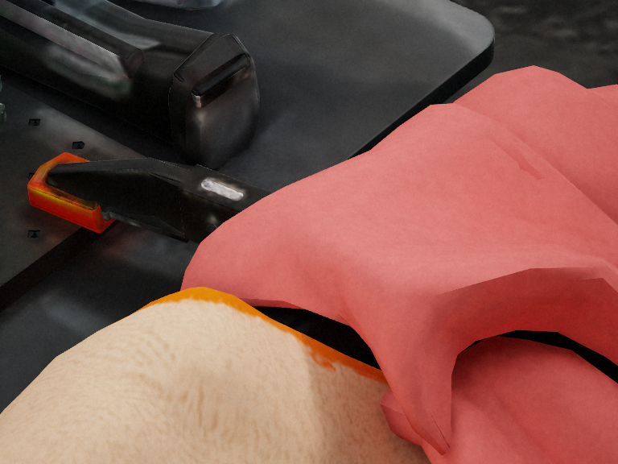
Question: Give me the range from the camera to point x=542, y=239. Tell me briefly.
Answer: Looks like 61.4 cm.

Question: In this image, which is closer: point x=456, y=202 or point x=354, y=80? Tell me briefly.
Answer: Point x=456, y=202 is nearer.

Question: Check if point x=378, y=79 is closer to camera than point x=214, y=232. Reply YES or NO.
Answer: NO

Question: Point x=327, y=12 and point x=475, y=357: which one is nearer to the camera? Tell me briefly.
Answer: Point x=475, y=357 is nearer.

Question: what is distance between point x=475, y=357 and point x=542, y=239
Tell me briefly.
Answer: approx 3.5 cm

